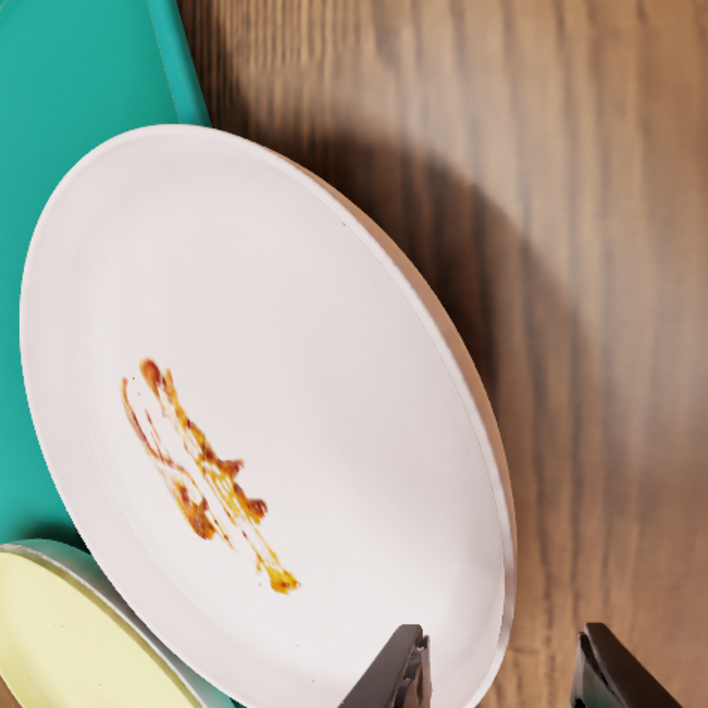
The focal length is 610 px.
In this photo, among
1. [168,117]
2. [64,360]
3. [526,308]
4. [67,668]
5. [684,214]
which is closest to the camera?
[684,214]

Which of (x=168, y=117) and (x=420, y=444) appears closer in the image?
(x=420, y=444)

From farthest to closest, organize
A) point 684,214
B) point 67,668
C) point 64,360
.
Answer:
1. point 67,668
2. point 64,360
3. point 684,214

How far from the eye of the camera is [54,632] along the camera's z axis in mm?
274

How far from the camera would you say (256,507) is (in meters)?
0.172

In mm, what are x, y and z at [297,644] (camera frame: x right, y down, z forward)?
(-22, 96, 188)

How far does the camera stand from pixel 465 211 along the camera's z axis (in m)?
0.144

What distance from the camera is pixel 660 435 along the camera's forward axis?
0.441 feet

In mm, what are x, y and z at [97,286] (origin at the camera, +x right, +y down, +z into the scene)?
(-83, -25, 187)

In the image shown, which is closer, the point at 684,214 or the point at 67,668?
the point at 684,214

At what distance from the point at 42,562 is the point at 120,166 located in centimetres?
16.6

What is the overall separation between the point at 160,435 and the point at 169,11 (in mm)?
127

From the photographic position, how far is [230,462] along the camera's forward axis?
0.567ft

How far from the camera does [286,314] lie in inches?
5.62

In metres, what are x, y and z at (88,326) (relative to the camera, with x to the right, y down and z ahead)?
(-0.091, -0.013, 0.198)

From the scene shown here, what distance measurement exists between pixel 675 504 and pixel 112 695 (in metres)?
0.289

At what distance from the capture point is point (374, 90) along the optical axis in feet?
0.480

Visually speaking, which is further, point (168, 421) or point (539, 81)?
point (168, 421)

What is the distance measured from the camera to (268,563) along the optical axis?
0.180 meters

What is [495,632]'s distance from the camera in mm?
120

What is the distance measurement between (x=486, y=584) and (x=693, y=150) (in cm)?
11.2

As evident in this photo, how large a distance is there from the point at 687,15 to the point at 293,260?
0.105 meters

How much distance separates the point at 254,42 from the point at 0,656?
0.340 metres
